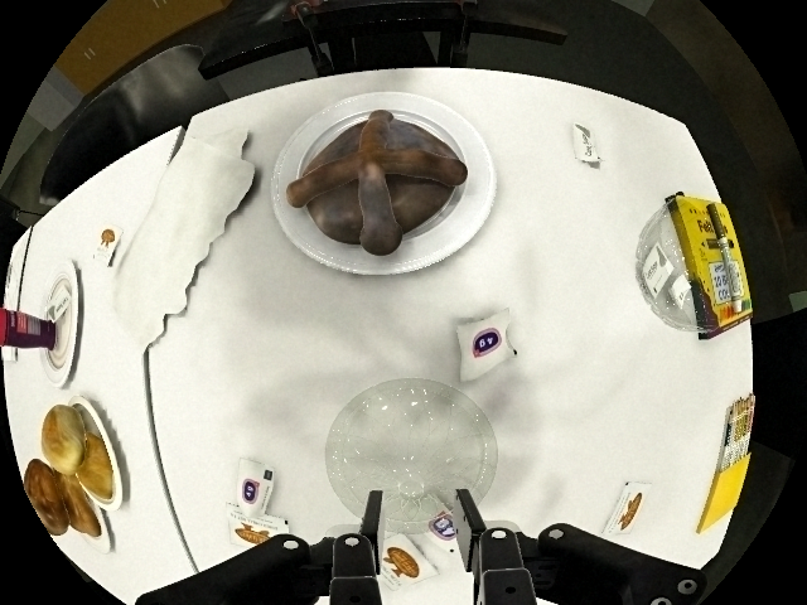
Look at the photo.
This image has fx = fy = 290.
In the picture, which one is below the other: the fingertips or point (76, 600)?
Point (76, 600) appears below the fingertips in the picture.

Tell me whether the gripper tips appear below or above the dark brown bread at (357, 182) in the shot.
In the shot, the gripper tips are below the dark brown bread at (357, 182).

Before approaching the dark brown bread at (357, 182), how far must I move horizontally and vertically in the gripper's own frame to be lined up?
It's 4.0cm left and 18.9cm up.

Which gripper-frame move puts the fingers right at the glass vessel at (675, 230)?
Estimate: 27.1cm right, 17.8cm up and 6.5cm forward.

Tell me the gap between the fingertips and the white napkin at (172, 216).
Looks like 32.4cm.

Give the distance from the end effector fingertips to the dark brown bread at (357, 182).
approx 20.2cm

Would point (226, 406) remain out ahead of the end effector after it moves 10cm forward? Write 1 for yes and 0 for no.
0

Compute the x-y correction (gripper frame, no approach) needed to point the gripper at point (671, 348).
You'd move 26.2cm right and 6.0cm up.

